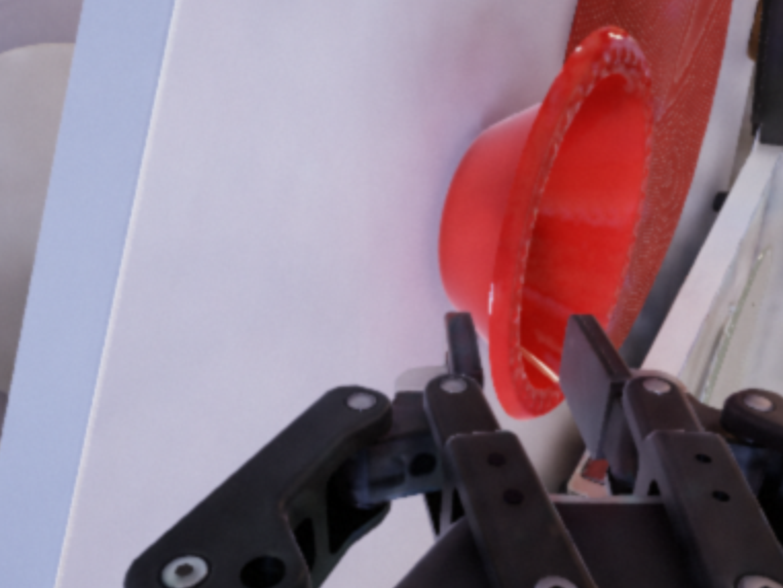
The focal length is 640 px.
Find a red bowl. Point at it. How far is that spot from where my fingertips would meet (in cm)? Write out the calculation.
Where the fingertips would meet: pixel (514, 345), depth: about 17.4 cm
Red bowl: pixel (506, 249), depth: about 19.5 cm
Forward = object depth - fingertip depth = 19.5 - 17.4 = 2.1 cm
Right of the fingertips: about 0.0 cm
Down from the fingertips: about -3.0 cm
Total distance = sqrt(forward^2 + right^2 + down^2) = sqrt(2.1^2 + 0.0^2 + (-3.0)^2) = 3.7 cm
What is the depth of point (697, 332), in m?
0.556
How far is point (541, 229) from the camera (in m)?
0.309
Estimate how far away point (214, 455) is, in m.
0.182
